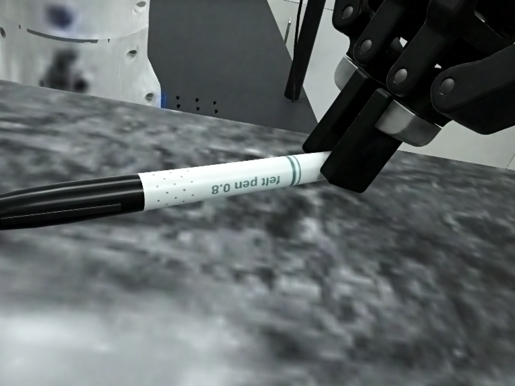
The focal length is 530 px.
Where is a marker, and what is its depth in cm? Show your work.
Location: (194, 190)
Edge pixels: (234, 162), (239, 194)
Apparent size = sqrt((239 - 234)^2 + (194 - 162)^2) = 32 px
True size ≈ 1.1 cm
Depth = focal length * true size / apparent size = 530 * 1.1 / 32 = 18.2 cm
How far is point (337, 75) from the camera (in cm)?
20.2
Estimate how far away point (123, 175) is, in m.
0.17
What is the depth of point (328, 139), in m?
0.20
